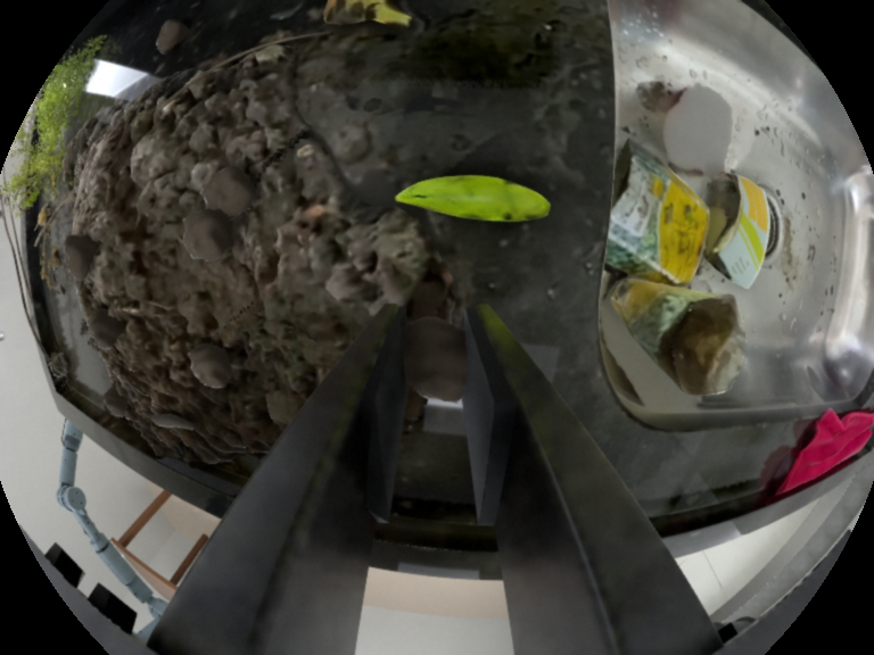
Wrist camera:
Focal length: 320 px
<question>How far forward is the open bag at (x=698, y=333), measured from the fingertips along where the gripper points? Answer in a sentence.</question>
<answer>The approach-axis offset between the TCP and the open bag at (x=698, y=333) is 0.096 m.</answer>
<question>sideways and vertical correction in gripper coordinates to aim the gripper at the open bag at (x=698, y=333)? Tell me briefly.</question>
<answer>Go 0.210 m right and 0.030 m down.</answer>
